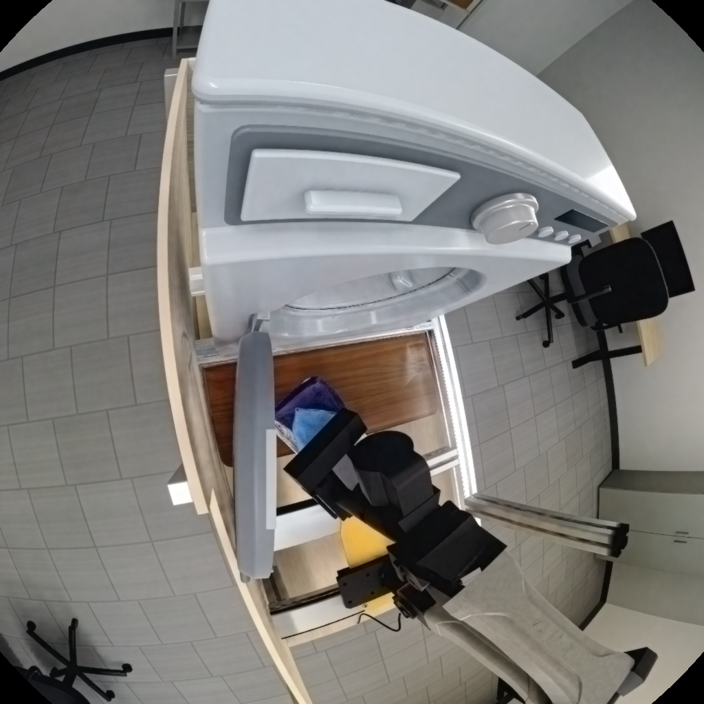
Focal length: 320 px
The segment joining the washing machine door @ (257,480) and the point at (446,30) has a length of 0.329 metres.
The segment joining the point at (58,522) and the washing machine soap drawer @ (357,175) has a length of 1.750 metres.
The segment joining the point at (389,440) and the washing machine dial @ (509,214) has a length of 0.210 metres.
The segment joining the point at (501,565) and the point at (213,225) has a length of 0.314 metres.
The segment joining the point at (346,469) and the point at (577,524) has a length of 0.387 metres.
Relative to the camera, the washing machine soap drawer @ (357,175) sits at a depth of 0.124 metres.
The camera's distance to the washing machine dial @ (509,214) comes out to 0.167 metres.
